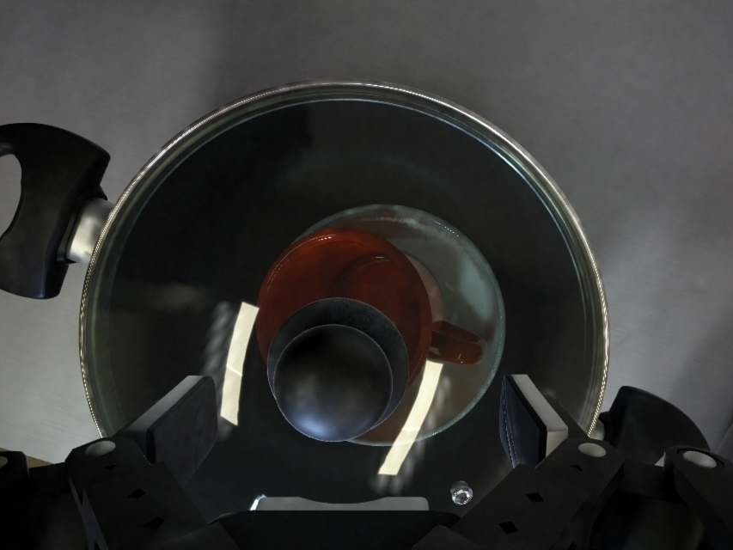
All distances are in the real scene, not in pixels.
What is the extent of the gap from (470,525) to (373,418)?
111mm

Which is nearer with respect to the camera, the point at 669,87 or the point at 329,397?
the point at 329,397

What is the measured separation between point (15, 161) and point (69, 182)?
151mm

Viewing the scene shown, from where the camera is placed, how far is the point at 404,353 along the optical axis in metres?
0.195

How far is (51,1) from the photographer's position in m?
0.314

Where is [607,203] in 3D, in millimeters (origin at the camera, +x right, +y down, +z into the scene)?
(164, -49, 312)

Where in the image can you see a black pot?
(42, 235)

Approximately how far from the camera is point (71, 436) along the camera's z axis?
34.8cm

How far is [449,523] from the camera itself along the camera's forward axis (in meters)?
0.073

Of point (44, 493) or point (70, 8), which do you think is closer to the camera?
point (44, 493)

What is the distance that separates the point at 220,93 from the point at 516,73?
0.196 metres

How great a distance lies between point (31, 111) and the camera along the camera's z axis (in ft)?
1.057

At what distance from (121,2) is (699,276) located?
42.8 centimetres

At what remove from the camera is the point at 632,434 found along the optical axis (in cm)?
22.0

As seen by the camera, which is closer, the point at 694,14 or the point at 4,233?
the point at 4,233

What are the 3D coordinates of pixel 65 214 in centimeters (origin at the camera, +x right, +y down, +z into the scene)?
(-13.9, -2.8, 22.3)

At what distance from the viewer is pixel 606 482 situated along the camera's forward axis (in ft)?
0.272

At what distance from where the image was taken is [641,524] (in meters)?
0.087
